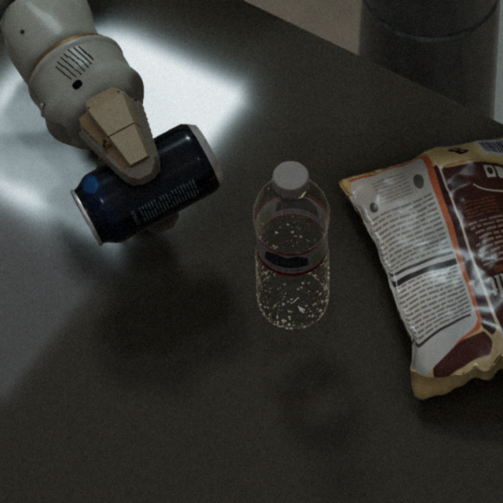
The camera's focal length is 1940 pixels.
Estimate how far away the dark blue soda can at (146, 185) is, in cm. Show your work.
Physical span ≈ 12.3 cm
Opposite edges: (84, 219), (212, 150)
Span in pixels = sqrt((212 - 84)^2 + (219 - 150)^2) = 145 px
Distance = focal length * physical span / span in pixels = 1940 * 12.3 / 145 = 164.6 cm
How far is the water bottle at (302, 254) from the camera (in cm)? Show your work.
Physical span ≈ 6.3 cm
Opposite edges: (255, 254), (329, 254)
Span in pixels = 329 - 255 = 74 px
Distance = focal length * physical span / span in pixels = 1940 * 6.3 / 74 = 165.2 cm
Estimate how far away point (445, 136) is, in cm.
181.7
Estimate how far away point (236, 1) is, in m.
1.912
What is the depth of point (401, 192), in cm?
174.1
